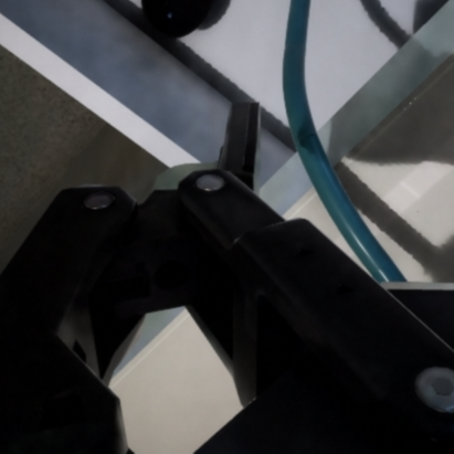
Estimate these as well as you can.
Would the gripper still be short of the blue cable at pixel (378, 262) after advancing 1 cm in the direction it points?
Yes.
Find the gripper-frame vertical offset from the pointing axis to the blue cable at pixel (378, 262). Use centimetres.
5.7 cm down.
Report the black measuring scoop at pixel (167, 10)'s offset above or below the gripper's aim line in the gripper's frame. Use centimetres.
2.6 cm down.
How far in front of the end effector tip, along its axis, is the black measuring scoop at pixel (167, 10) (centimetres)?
21.1 cm.
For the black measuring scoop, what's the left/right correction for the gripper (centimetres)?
9.3 cm left.
